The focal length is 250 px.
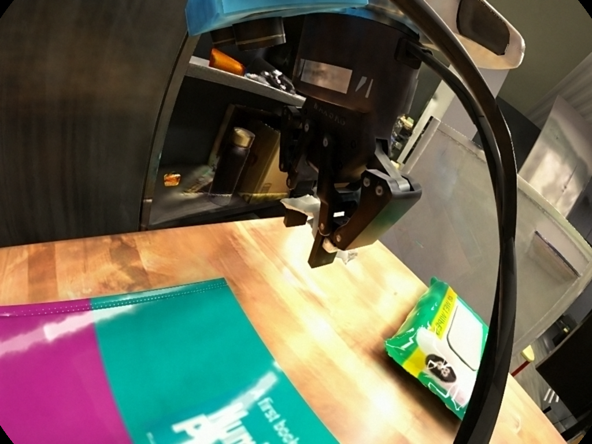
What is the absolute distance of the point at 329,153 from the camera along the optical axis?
0.141 metres

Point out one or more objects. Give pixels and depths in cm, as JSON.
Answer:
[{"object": "black flask", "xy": [228, 173], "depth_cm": 66.5}]

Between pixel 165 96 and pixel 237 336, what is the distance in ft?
1.340

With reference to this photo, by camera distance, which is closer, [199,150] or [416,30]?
[416,30]

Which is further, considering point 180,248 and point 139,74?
point 139,74

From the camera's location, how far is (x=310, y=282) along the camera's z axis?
26.5 centimetres

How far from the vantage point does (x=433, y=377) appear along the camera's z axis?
179mm

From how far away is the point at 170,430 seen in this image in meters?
0.080

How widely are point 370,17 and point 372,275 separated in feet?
1.026

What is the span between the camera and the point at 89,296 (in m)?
0.130

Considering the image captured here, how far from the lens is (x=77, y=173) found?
0.303m

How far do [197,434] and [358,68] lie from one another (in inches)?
7.79

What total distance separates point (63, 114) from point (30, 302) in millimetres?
302

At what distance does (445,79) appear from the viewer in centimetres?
7.4

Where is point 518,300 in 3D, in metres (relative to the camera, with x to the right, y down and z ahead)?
(0.986, 0.349, 0.740)

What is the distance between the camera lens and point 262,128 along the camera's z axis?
0.721 meters

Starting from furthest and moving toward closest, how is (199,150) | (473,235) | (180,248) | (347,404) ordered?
1. (473,235)
2. (199,150)
3. (180,248)
4. (347,404)

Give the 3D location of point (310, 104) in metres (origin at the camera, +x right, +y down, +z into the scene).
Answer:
(0.010, -0.084, 0.163)
